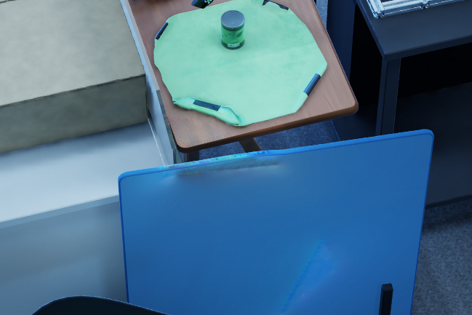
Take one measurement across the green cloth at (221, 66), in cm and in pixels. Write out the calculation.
Physical size ~ 29.7 cm
Opposite edges: (162, 81), (317, 43)
Size in pixels = sqrt((317 - 162)**2 + (81 - 43)**2) = 160 px
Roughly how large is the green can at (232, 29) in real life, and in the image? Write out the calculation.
Physical size ~ 7.4 cm
Opposite edges: (232, 10), (232, 50)
Size in pixels = 50 - 10 = 40 px
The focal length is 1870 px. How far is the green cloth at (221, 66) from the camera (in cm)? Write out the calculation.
Distance = focal length * physical size / size in pixels = 1870 * 29.7 / 160 = 347.1 cm
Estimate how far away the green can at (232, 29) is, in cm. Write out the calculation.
Distance = focal length * physical size / size in pixels = 1870 * 7.4 / 40 = 345.9 cm
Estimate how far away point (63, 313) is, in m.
3.385
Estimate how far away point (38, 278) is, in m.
3.517
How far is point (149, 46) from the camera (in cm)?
345.2
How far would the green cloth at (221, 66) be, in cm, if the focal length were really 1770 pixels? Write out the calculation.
Distance = focal length * physical size / size in pixels = 1770 * 29.7 / 160 = 328.6 cm
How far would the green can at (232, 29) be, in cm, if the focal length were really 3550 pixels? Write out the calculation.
Distance = focal length * physical size / size in pixels = 3550 * 7.4 / 40 = 656.8 cm
